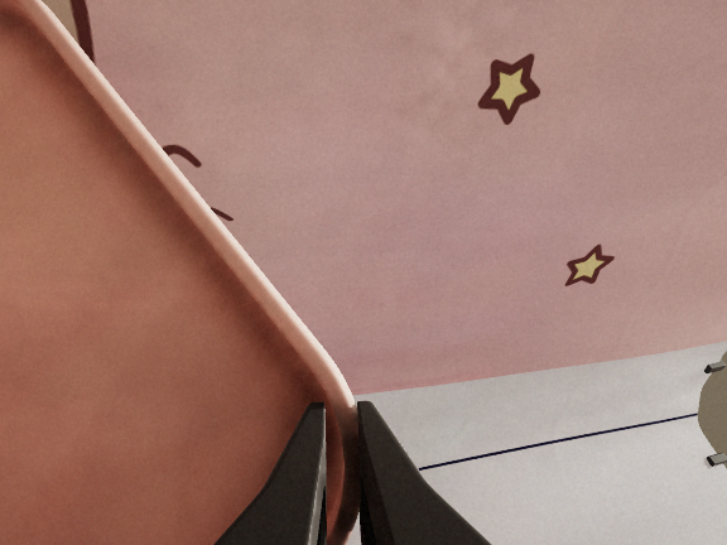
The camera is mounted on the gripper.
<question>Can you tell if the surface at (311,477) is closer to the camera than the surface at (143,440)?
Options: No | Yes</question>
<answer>Yes</answer>
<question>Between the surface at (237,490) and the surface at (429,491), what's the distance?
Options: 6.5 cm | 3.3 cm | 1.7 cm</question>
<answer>6.5 cm</answer>
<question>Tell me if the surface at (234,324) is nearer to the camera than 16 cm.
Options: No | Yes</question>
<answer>Yes</answer>
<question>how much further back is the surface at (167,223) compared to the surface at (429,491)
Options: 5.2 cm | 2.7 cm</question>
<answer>5.2 cm</answer>
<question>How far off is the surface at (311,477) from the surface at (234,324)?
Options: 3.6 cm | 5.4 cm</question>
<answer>5.4 cm</answer>
